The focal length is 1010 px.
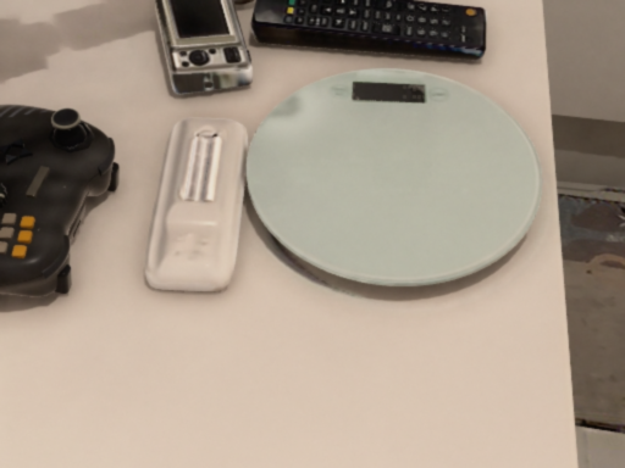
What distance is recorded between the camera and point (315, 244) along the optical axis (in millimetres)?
602

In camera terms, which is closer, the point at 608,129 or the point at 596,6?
the point at 596,6

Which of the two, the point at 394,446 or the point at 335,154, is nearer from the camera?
the point at 394,446

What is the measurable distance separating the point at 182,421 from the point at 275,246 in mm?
131

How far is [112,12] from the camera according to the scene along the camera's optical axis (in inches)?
30.49

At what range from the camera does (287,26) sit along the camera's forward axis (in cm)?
73.3

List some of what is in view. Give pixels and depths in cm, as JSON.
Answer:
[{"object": "round pale green kitchen scale", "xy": [448, 202], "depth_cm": 62.5}]

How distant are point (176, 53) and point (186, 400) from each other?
26.7 cm

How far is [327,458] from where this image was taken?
20.91 inches

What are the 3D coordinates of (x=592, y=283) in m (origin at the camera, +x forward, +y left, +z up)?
(1.632, -0.451, -0.080)

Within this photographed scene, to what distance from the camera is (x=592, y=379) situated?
1512 millimetres

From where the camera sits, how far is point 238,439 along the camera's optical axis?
538mm

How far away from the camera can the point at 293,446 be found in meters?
0.536

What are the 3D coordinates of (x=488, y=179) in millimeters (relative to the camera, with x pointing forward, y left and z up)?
(637, -111, 34)

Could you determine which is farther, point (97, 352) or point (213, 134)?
point (213, 134)

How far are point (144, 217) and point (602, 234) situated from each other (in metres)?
1.215

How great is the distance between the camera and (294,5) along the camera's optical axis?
29.40 inches

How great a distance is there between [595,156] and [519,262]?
1186 mm
